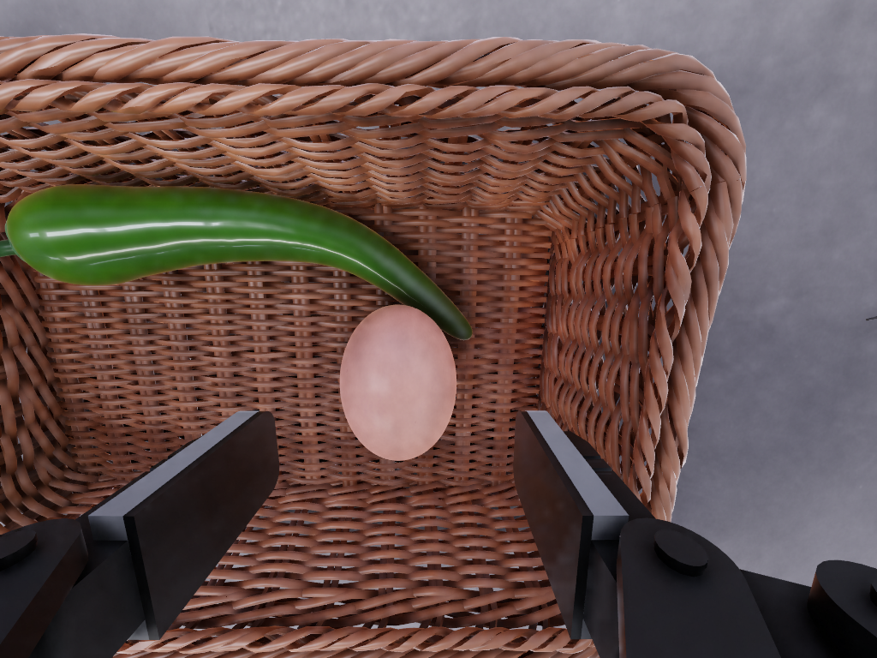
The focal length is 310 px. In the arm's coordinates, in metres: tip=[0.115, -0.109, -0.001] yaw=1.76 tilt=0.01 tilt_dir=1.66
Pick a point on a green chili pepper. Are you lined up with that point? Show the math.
Green chili pepper: pixel (74, 223)
Where the gripper would land: (402, 414)
Offset right in the image: about -0.102 m
Offset up in the image: about 0.059 m
Image right, in the arm's axes = (cos(yaw), sin(yaw)) = (cos(1.76), sin(1.76)) = (-0.188, 0.982)
Image up, in the arm's axes = (-sin(yaw), cos(yaw)) = (-0.982, -0.188)
Move = offset right * image right + offset up * image up = -0.102 * (-0.188, 0.982) + 0.059 * (-0.982, -0.188) = (-0.039, -0.111) m
New position = tip + move = (0.115, -0.109) + (-0.039, -0.111) = (0.076, -0.220) m
Distance to move = sqrt((-0.039)^2 + (-0.111)^2) = 0.118 m
Lined up (within 0.02 m)? 0.118 >= 0.02, so no
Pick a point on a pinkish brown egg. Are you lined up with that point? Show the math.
Pinkish brown egg: pixel (421, 378)
Where the gripper would land: (402, 414)
Offset right in the image: about 0.006 m
Offset up in the image: about 0.011 m
Image right, in the arm's axes = (cos(yaw), sin(yaw)) = (cos(1.76), sin(1.76)) = (-0.188, 0.982)
Image up, in the arm's axes = (-sin(yaw), cos(yaw)) = (-0.982, -0.188)
Move = offset right * image right + offset up * image up = 0.006 * (-0.188, 0.982) + 0.011 * (-0.982, -0.188) = (-0.012, 0.004) m
New position = tip + move = (0.115, -0.109) + (-0.012, 0.004) = (0.103, -0.105) m
Distance to move = sqrt((-0.012)^2 + 0.004^2) = 0.013 m
Lined up (within 0.02 m)? 0.013 < 0.02, so yes
